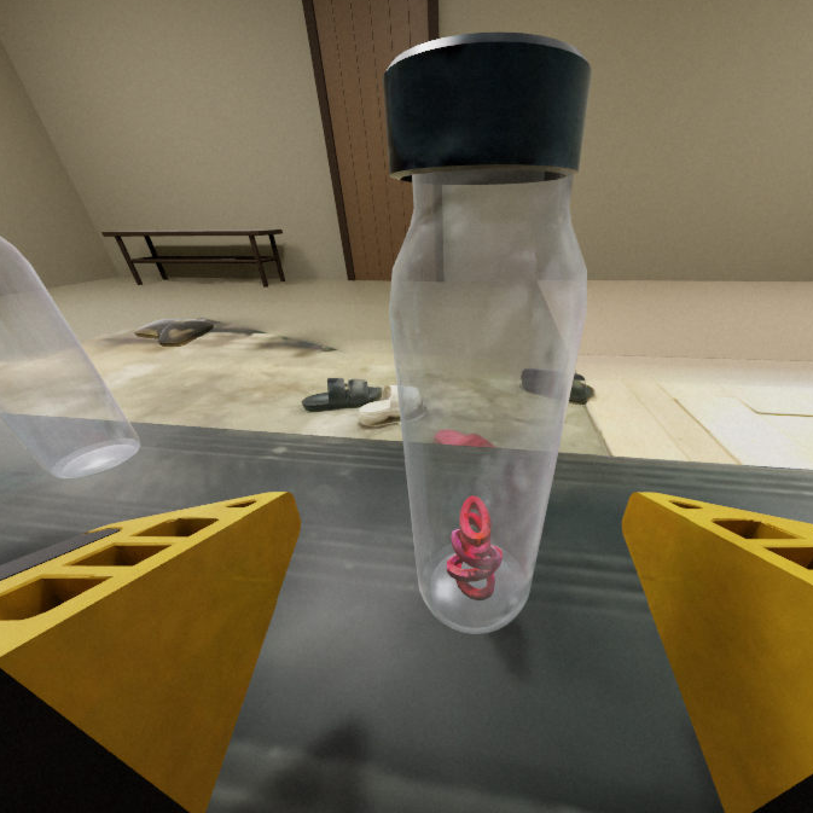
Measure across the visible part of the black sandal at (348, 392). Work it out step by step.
Real size ≈ 24.9 cm
Endpoints: (308, 396), (380, 389)
Size in the image = √((380 - 308)² + (396 - 389)²) = 72 px
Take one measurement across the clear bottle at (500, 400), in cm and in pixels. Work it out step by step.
Real size ≈ 4.0 cm
Endpoints: (398, 400), (568, 400)
Size in the image = 568 - 398 = 170 px
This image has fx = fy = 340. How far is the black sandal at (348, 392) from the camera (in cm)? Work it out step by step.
Depth = focal length × real size / size in the image = 340 × 24.9 / 72 = 117.6 cm
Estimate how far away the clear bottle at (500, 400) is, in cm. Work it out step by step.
Depth = focal length × real size / size in the image = 340 × 4.0 / 170 = 8.0 cm
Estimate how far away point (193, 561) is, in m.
0.061
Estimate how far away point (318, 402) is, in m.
1.145
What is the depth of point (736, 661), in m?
0.062
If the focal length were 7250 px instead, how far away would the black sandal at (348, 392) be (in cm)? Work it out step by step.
Depth = focal length × real size / size in the image = 7250 × 24.9 / 72 = 2507.3 cm
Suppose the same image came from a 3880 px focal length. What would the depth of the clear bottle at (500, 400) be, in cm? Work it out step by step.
Depth = focal length × real size / size in the image = 3880 × 4.0 / 170 = 91.3 cm
